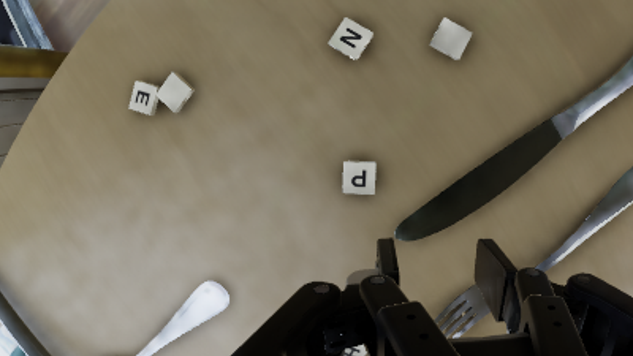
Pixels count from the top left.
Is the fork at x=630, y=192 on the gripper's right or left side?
right
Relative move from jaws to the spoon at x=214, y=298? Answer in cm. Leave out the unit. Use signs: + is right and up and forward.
(-13.6, -6.1, +5.8)
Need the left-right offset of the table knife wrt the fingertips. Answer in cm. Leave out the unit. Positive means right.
+7.6
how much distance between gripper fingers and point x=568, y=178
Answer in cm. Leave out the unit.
12.3
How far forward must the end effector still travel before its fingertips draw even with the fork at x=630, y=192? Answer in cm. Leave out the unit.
5.9
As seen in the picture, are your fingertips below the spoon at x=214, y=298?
no
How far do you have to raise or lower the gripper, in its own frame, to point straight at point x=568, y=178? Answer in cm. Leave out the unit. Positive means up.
+2.4
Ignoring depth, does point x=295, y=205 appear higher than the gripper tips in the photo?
yes
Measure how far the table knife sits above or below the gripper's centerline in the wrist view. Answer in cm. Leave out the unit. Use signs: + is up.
+4.5
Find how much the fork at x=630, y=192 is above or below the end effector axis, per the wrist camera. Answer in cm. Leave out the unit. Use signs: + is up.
+1.7
